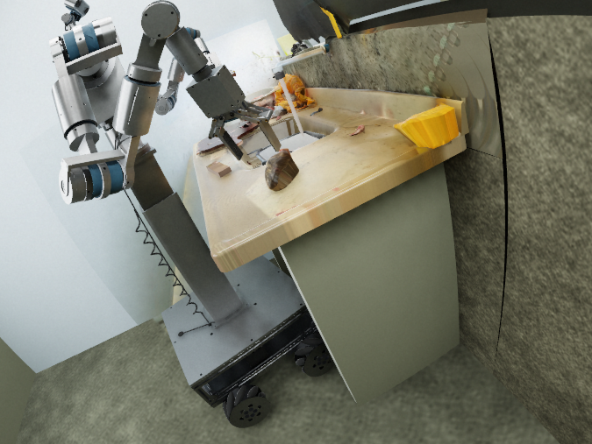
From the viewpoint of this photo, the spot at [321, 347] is 122.7 cm away.
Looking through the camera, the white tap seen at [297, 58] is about 108.5 cm away.
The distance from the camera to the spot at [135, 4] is 135.0 cm.
